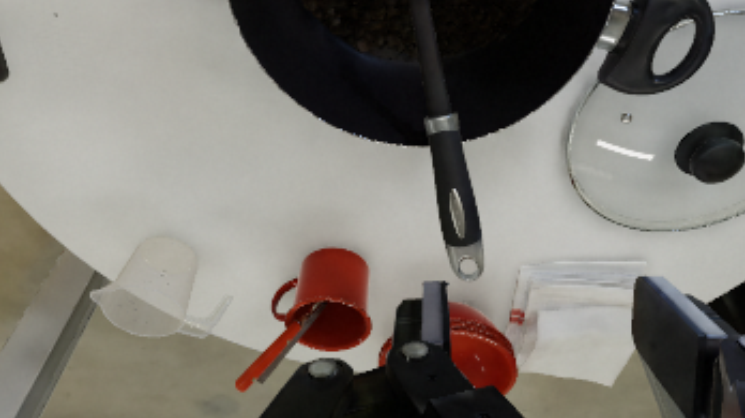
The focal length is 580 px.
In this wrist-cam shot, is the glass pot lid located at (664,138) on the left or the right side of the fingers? right
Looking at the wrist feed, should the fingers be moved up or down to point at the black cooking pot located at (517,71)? up
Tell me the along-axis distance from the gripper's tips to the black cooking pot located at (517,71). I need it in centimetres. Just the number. 30.9
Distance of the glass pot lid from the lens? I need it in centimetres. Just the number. 51.9
